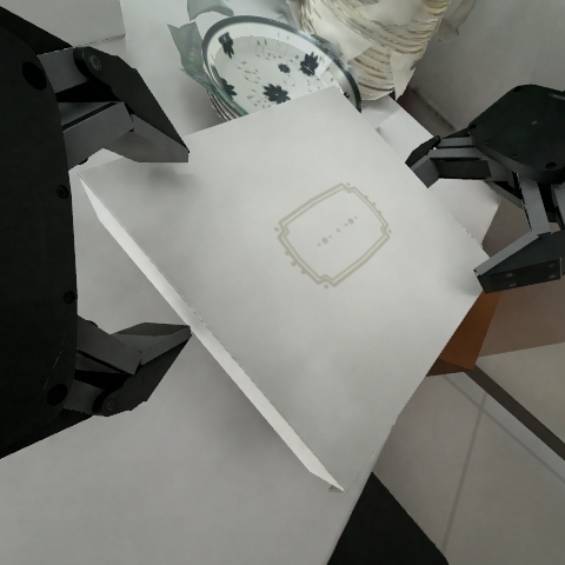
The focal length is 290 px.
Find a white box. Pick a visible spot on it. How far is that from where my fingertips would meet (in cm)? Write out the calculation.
Where the fingertips would meet: pixel (177, 246), depth ≈ 15.6 cm
White box: pixel (314, 197), depth ≈ 18.2 cm
Ahead = object depth − fingertip depth = 18.2 − 15.6 = 2.6 cm
Right of the fingertips ≈ 7.5 cm
Down from the fingertips ≈ -3.4 cm
Distance = √(ahead² + right² + down²) = √(2.6² + 7.5² + (-3.4)²) = 8.6 cm
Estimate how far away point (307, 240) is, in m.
0.168
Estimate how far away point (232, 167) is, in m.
0.167
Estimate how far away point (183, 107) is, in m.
0.333
